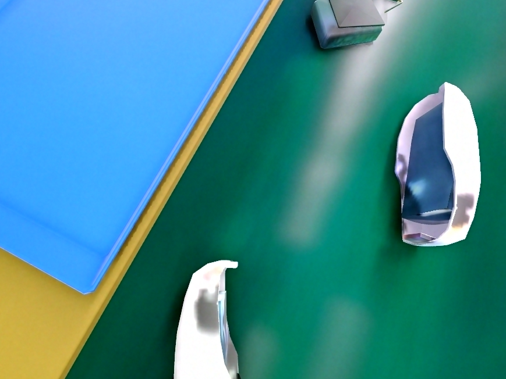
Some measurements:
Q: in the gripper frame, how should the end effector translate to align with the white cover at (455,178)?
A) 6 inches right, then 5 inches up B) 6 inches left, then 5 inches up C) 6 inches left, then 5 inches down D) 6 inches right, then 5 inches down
A) 6 inches right, then 5 inches up

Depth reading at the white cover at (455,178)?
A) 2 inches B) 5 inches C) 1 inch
B) 5 inches

